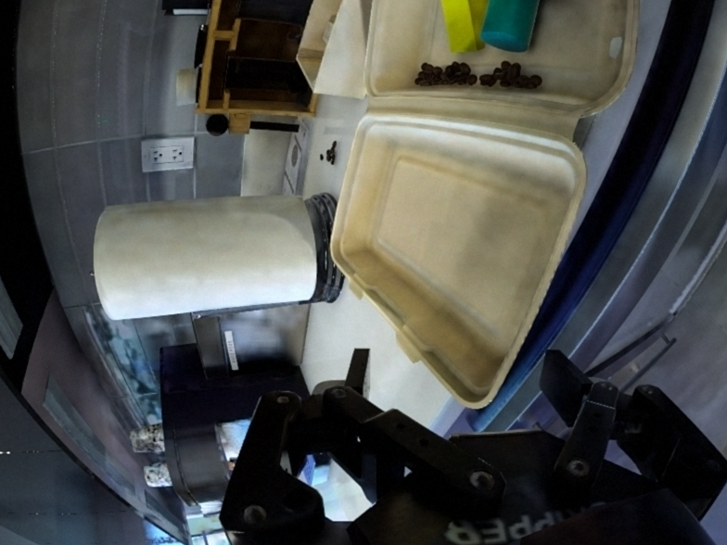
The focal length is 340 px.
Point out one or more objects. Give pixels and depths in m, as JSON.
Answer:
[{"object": "white paper towel roll", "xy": [214, 245], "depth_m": 0.372}, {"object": "green round block", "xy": [500, 19], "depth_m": 0.143}]

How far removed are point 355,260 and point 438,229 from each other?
0.311ft

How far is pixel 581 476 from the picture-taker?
5.7 centimetres

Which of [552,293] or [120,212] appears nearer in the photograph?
[552,293]

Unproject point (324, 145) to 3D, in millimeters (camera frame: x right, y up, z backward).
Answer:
(-63, 196, -501)

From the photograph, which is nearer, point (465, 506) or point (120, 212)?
point (465, 506)

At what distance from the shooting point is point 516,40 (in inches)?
5.78

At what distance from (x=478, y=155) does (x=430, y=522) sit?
192 mm

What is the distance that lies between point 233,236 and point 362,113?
20.9 centimetres

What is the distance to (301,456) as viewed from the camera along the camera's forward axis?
10.5 cm

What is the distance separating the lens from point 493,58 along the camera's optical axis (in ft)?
0.624

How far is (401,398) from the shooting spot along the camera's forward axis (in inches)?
13.50

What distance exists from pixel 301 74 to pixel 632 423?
600 mm

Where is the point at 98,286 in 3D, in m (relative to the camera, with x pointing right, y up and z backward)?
(-0.308, -0.011, -0.315)

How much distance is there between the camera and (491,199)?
0.188 m

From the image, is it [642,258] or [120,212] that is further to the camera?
[120,212]

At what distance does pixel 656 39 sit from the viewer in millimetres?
111

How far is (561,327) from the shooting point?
22.3cm
